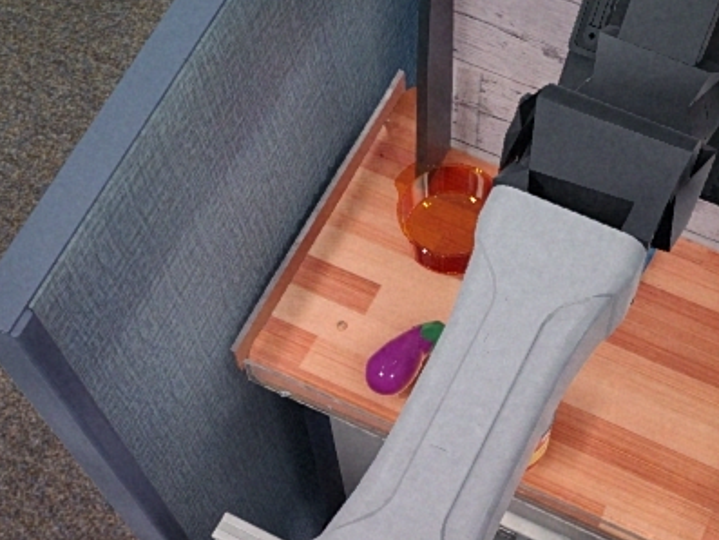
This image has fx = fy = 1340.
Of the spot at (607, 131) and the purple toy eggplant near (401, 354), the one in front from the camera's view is the spot at (607, 131).
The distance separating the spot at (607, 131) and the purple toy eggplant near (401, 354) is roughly forty-six centimetres.
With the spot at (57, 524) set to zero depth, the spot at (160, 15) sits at thirty-four centimetres.
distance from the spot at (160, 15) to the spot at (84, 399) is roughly one hundred eight centimetres
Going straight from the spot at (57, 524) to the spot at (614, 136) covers one hundred thirteen centimetres.
